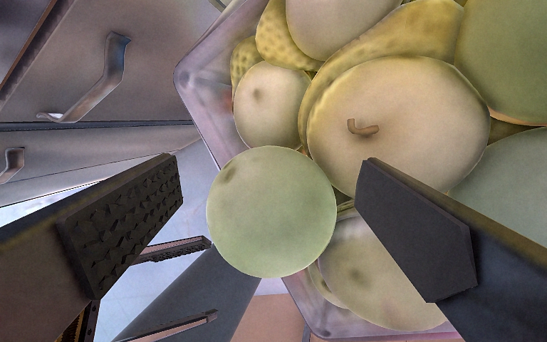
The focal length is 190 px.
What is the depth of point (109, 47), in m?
0.23
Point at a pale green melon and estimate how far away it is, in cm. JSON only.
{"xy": [262, 213], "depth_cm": 10.6}
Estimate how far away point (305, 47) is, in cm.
14.4
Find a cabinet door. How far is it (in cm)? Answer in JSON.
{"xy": [104, 147], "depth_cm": 58.2}
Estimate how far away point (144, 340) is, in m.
0.12
